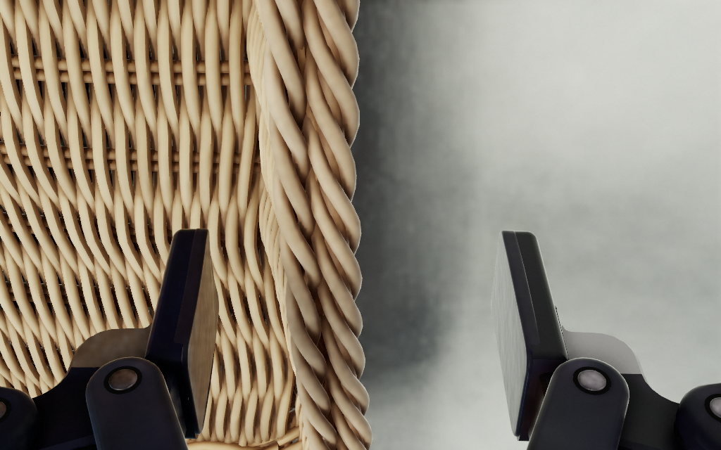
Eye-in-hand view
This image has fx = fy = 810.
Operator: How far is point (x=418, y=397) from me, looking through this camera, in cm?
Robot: about 27.0 cm
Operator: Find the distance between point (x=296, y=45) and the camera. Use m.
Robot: about 0.133 m
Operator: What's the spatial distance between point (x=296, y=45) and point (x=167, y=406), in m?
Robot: about 0.061 m
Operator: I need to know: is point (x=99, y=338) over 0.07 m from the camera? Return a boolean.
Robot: true
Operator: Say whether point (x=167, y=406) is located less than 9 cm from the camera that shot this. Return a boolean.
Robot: false
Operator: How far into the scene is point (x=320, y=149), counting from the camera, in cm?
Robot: about 14.4 cm
